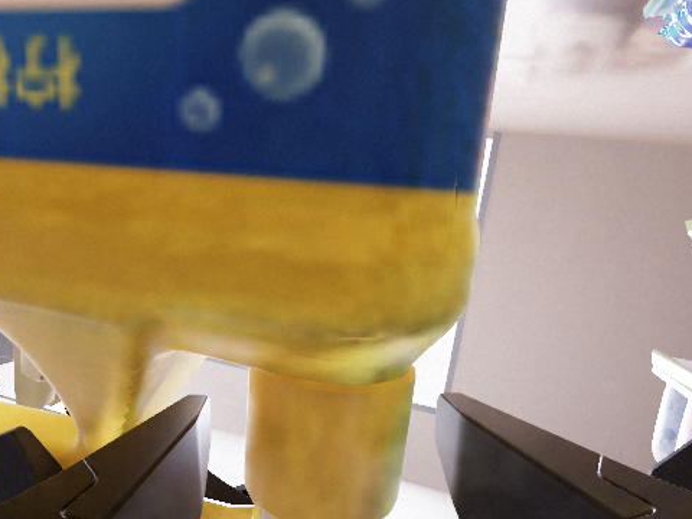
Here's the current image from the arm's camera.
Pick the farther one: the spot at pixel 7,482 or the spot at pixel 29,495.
the spot at pixel 7,482
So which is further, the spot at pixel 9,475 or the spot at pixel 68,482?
the spot at pixel 9,475
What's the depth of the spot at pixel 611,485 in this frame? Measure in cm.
6.8 centimetres
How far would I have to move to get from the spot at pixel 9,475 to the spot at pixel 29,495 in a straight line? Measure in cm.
6.8 centimetres
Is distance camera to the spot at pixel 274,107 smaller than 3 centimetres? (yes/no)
no
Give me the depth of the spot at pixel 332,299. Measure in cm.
7.2 centimetres
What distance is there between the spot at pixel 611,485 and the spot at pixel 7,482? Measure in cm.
11.7 centimetres
